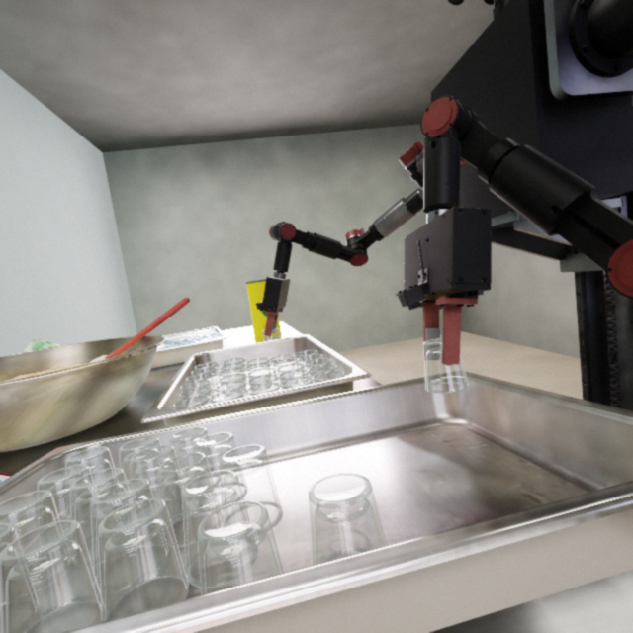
depth reading for the clear glass seen at (440, 383): 42.9 centimeters
additional distance point (442, 281) beyond point (557, 481): 9.6 centimeters
est. distance the clear glass seen at (440, 383) to point (598, 341): 58.4 centimeters
point (598, 341) range from camera: 78.2 centimeters
